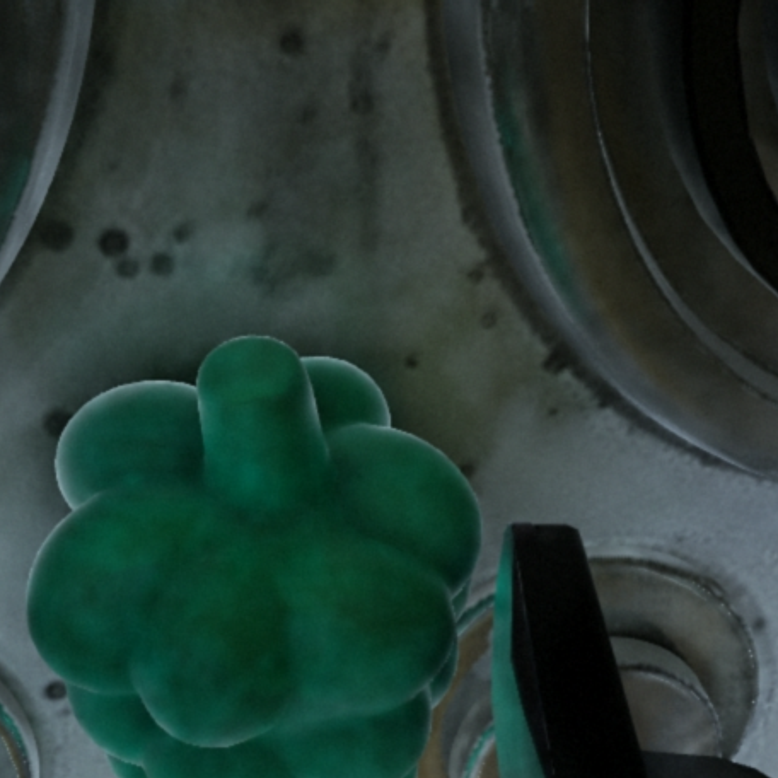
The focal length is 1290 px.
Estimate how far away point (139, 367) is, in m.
0.135
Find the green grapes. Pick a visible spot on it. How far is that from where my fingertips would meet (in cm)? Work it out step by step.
Where the fingertips would meet: pixel (193, 564), depth: about 12.4 cm
Green grapes: pixel (307, 638), depth: about 10.5 cm
Ahead = object depth - fingertip depth = 10.5 - 12.4 = -1.9 cm
Right of the fingertips: about 1.2 cm
Down from the fingertips: about 0.4 cm
Straight-line distance = sqrt(ahead^2 + right^2 + down^2) = sqrt((-1.9)^2 + 1.2^2 + 0.4^2) = 2.3 cm
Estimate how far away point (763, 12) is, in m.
0.120
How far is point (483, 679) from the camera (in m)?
0.161
